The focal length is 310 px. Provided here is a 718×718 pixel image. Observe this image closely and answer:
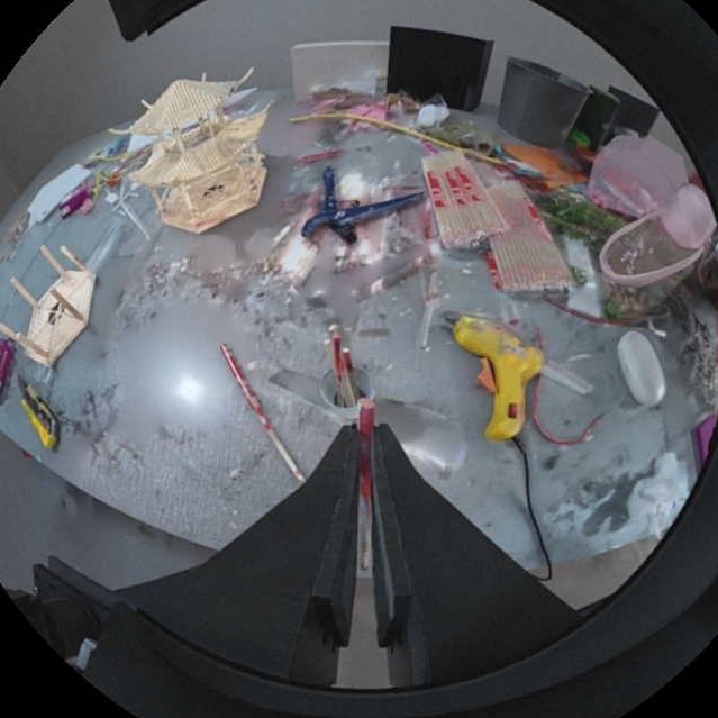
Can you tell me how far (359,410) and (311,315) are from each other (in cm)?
26.6

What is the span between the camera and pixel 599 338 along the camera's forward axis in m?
0.33

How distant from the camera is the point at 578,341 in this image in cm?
32.5

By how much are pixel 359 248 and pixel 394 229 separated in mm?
62

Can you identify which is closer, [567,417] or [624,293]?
[567,417]

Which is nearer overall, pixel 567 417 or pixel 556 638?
pixel 556 638

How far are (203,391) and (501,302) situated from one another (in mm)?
358

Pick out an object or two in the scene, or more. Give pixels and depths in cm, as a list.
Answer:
- yellow hot glue gun (484,342): 30.2 cm
- beige stick pavilion model (189,199): 35.3 cm
- pale pink container (690,226): 28.5 cm

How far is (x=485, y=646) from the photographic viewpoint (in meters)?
0.02

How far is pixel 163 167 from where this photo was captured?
1.056ft

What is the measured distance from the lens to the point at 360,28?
0.71m

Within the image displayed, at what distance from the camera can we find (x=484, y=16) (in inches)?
23.01

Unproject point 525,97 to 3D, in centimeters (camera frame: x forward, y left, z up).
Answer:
(44.6, -36.5, 58.0)

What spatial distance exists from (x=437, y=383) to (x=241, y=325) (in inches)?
8.87

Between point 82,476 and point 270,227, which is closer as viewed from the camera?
point 82,476

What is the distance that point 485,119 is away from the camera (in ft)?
1.94

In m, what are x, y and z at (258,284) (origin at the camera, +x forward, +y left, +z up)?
(0.361, 0.123, 0.089)

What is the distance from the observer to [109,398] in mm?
300
